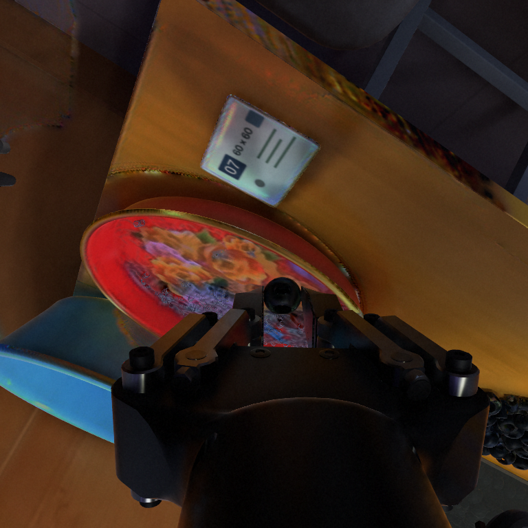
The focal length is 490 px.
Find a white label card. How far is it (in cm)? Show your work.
Pixel: (256, 139)
Opposite edges: (213, 129), (299, 177)
Size in pixels = √((299 − 213)² + (177 − 129)²) = 98 px
Actual size ≈ 5.0 cm
Distance from the camera = focal length × actual size / size in pixels = 490 × 5.0 / 98 = 25.0 cm
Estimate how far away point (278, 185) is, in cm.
26.6
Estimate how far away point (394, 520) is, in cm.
6.5
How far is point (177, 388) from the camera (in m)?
0.12
